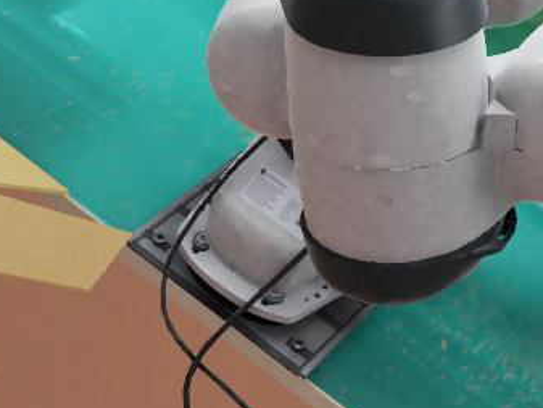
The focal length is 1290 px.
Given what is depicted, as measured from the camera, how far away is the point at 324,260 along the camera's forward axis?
723 millimetres

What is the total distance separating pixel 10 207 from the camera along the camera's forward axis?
114.8cm

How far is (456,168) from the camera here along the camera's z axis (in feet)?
2.22

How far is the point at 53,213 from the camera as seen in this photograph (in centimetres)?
115.4

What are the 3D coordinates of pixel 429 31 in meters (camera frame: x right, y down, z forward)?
(0.078, -0.085, 0.629)

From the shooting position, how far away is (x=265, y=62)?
0.74 m

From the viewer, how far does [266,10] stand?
29.20 inches

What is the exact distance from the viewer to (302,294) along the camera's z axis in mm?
1137

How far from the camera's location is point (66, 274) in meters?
1.11

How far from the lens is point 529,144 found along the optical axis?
67.0 cm

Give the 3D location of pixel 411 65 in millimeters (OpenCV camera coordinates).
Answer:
(70, -69, 637)

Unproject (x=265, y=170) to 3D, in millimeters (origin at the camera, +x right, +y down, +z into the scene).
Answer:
(-5, -29, 1118)
